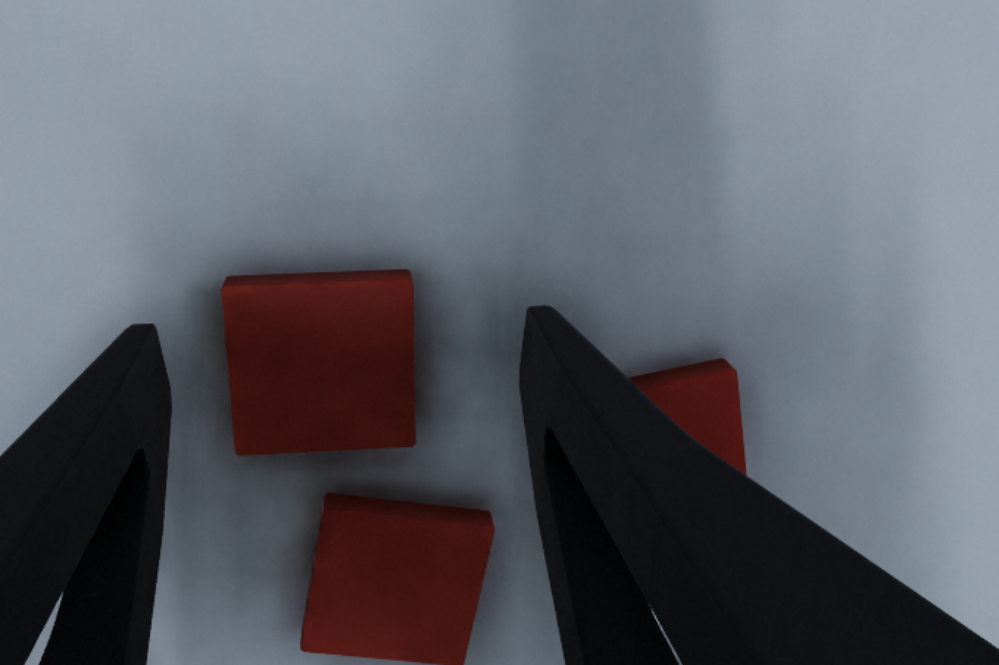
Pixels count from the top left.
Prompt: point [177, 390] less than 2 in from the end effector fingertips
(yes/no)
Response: Yes.

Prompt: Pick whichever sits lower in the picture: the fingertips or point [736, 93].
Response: In the picture, the fingertips appear lower than point [736, 93].

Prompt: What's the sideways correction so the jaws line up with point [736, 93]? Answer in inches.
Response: That's 2.1 in to the right.

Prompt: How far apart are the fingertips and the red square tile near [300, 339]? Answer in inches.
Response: Distance is 0.4 in.

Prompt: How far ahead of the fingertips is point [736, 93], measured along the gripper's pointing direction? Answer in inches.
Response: That'd be 0.9 in.

